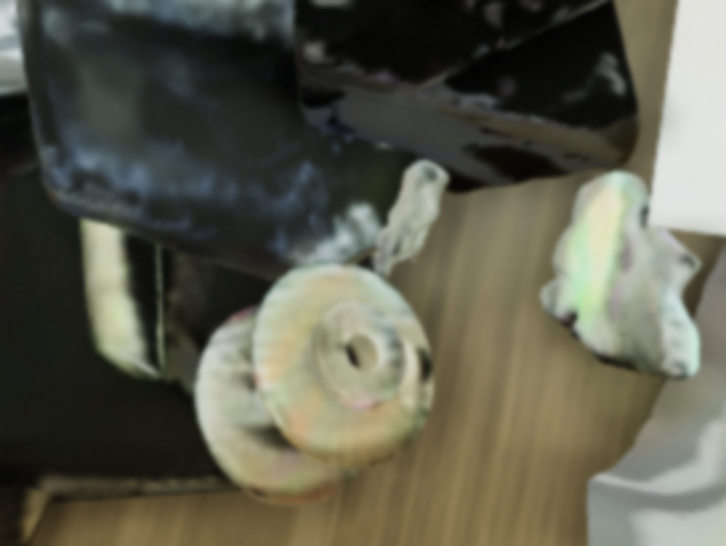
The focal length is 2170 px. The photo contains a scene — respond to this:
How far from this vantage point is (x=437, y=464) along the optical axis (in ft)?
1.976

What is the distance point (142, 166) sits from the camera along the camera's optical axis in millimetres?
551

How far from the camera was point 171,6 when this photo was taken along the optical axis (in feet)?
1.814

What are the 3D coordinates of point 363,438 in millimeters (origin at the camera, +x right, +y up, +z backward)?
(0, -42, -558)

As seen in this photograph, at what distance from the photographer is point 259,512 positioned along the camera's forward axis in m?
0.593

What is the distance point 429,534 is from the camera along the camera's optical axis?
593 millimetres

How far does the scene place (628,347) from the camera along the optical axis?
0.598 m

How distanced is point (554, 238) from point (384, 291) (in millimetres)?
75

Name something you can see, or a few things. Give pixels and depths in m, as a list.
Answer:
- spool (336,342): 0.563 m

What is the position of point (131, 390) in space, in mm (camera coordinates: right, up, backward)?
(-64, -32, -598)

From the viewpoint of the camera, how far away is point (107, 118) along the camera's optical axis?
542 millimetres

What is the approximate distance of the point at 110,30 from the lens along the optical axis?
541 millimetres
